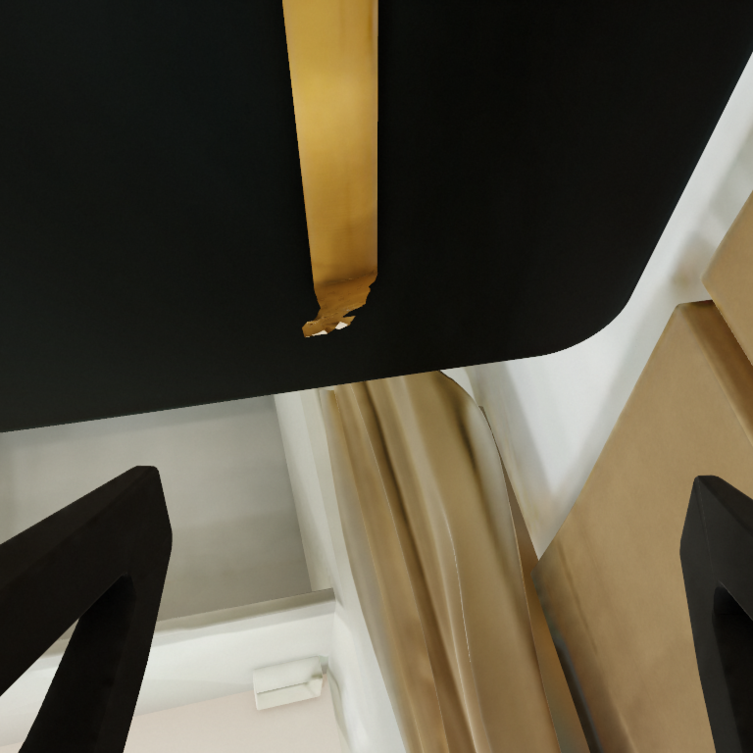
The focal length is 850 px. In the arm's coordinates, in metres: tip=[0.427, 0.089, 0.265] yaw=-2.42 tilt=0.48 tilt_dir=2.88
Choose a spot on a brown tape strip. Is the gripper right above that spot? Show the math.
Brown tape strip: pixel (337, 148)
Spot straight below the gripper: above the picture
Gap right in the picture ≈ 0.032 m
Gap up in the picture ≈ -0.208 m
Picture right, in the arm's axes = (cos(yaw), sin(yaw)) = (cos(-2.42), sin(-2.42)) = (-0.751, -0.661)
Picture up, in the arm's axes = (-sin(yaw), cos(yaw)) = (0.661, -0.751)
Move = gap right × picture right + gap up × picture up = 0.032 × (-0.751, -0.661) + (-0.208) × (0.661, -0.751) = (-0.162, 0.135) m
New position = tip + move = (0.427, 0.089) + (-0.162, 0.135) = (0.265, 0.224) m
Distance to move = √((-0.162)² + 0.135²) = 0.211 m
Lined up (within 0.02 m)? 0.211 ≥ 0.02, so no
